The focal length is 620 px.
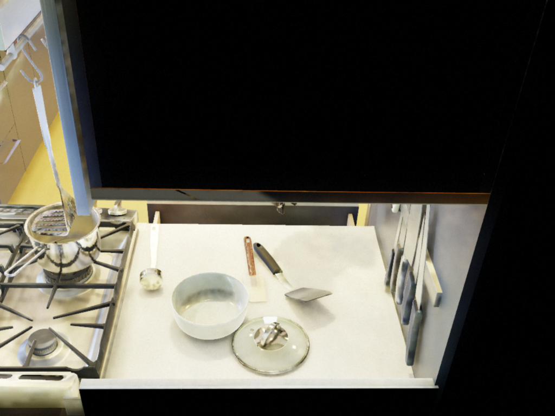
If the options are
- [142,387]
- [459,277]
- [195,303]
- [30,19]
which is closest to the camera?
[30,19]

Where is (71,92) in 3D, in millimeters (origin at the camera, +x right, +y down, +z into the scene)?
(-275, -154, 829)

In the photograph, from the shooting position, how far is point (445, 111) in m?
0.86

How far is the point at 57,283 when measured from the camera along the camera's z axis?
1.47 metres

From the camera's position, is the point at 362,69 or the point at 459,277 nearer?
the point at 362,69

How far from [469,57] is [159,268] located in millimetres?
1020

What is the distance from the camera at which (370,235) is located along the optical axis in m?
1.75

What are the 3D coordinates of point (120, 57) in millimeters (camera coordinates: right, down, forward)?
(-202, -192, 795)

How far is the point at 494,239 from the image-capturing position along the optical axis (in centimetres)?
102.0

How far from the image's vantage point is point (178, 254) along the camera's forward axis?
164.5cm

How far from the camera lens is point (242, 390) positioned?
1177mm

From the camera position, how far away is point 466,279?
104.2 cm

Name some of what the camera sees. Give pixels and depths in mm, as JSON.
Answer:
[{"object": "carving knife", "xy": [412, 282], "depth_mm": 1311}, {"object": "spatula", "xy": [304, 295], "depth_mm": 1476}, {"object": "bowl", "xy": [215, 314], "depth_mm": 1466}, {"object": "glass pot lid", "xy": [253, 348], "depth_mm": 1365}, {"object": "metal kitchen utensil", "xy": [64, 193], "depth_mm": 1047}]

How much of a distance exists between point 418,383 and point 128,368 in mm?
606

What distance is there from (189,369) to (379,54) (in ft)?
2.70

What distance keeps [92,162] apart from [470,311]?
0.70m

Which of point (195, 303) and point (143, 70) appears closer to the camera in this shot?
point (143, 70)

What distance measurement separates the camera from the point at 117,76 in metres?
0.81
